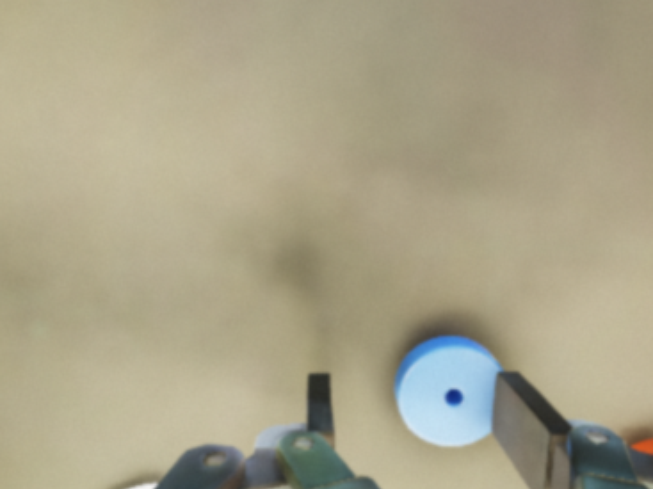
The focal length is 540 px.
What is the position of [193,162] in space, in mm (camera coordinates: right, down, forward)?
(-40, -24, 164)

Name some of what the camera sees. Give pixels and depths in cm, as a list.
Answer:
- blue disc (472, 386): 16.6 cm

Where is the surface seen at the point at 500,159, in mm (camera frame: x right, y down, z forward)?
(53, -26, 164)

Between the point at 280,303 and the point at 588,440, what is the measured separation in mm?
94

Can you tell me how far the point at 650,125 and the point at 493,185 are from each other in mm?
50

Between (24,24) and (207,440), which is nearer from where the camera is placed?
(24,24)

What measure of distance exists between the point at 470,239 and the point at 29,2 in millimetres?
145

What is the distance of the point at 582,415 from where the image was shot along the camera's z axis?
17.9 centimetres

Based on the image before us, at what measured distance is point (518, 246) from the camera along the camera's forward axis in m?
0.169

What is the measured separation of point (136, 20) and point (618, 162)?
149 millimetres

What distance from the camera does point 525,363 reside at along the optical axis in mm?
176

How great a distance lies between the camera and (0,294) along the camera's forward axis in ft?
0.564

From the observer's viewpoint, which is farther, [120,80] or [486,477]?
[486,477]

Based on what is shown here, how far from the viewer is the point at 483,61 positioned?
0.520 ft

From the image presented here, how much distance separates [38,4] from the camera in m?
0.156

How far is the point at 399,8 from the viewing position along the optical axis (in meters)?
0.156

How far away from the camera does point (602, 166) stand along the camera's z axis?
0.538 ft
